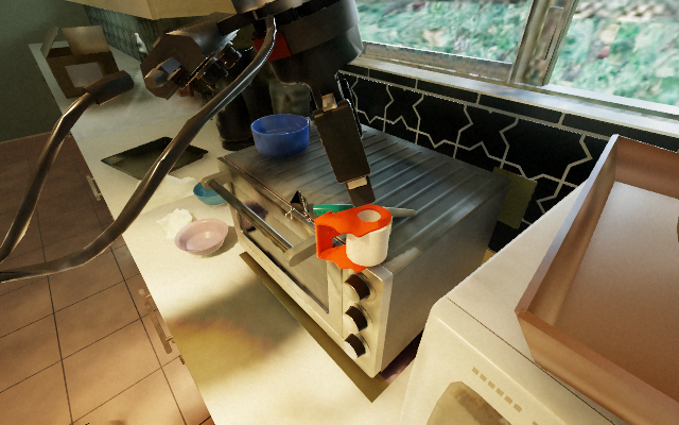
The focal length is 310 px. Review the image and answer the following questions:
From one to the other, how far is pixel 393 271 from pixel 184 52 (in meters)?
0.279

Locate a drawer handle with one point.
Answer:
(162,335)

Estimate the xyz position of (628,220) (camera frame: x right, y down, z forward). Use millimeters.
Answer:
(304, 8, 329)

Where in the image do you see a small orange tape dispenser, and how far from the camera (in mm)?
(368, 231), 325 mm

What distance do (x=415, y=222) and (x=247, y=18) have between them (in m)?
0.301

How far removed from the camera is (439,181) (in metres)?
0.505

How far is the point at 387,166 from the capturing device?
0.546 meters

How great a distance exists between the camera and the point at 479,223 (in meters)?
0.491

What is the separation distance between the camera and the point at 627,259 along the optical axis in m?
0.284

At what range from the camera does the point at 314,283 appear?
495mm

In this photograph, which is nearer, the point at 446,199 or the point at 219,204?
the point at 446,199

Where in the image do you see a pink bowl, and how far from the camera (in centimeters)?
(212, 232), 78.2 centimeters

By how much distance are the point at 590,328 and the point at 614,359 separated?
23 mm

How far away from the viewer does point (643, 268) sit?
275 millimetres

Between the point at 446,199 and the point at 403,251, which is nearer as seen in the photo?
the point at 403,251

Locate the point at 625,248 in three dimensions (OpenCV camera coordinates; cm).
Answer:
(27.0, 3.4, 29.6)

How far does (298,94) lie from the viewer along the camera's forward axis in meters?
0.911

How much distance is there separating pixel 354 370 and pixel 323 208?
0.281 m

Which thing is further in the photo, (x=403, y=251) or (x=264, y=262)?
(x=264, y=262)

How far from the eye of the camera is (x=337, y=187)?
1.617 feet
